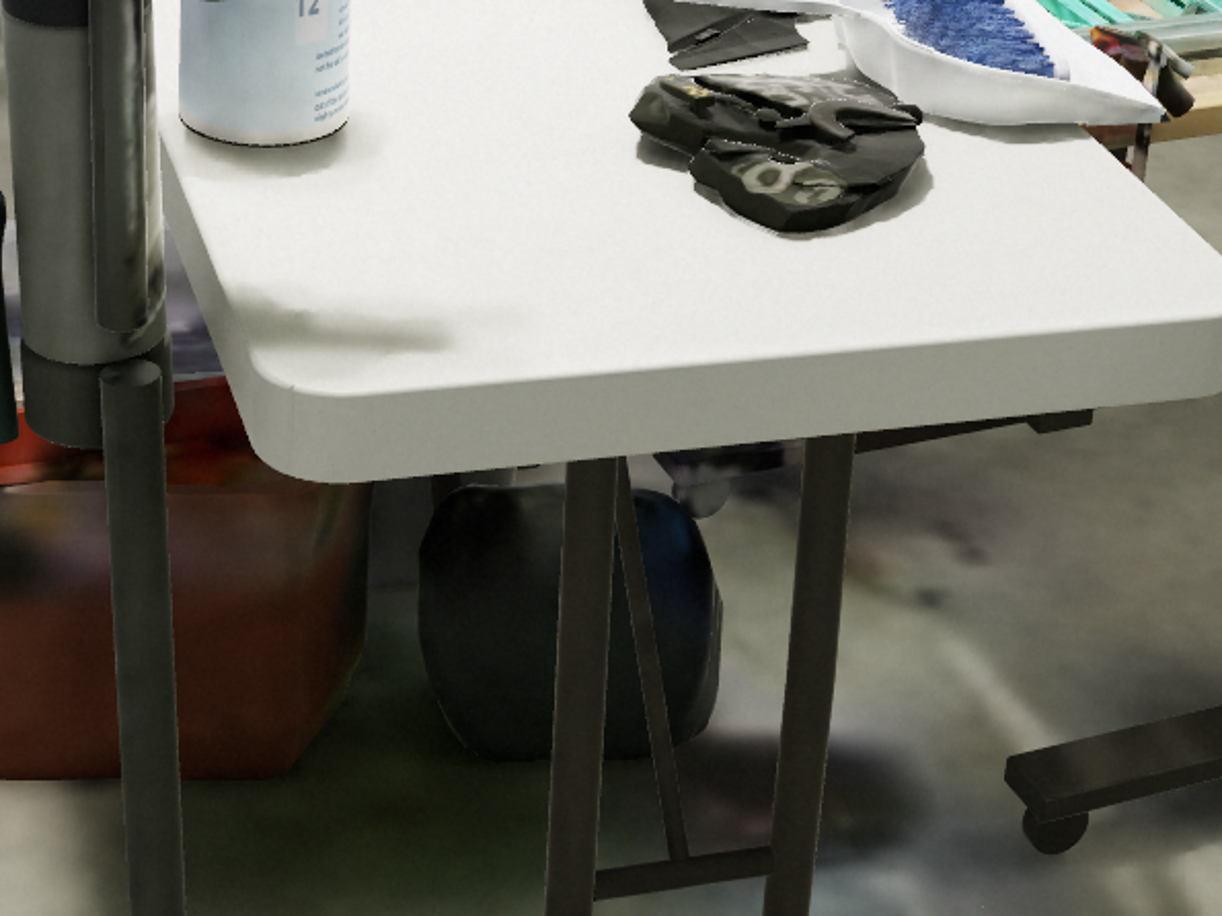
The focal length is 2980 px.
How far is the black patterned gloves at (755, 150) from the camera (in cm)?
190.2
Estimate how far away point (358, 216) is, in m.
1.793
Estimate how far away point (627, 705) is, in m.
2.758
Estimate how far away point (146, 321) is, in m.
1.669
